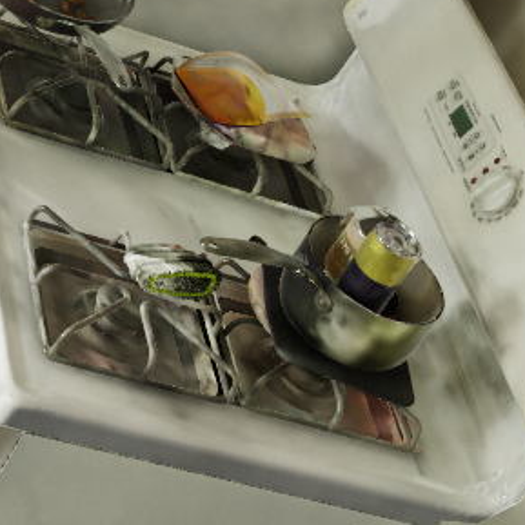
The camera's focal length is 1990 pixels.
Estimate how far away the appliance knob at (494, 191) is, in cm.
223.9
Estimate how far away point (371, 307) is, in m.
2.068
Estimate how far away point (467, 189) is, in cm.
225.6
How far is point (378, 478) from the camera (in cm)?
204.4
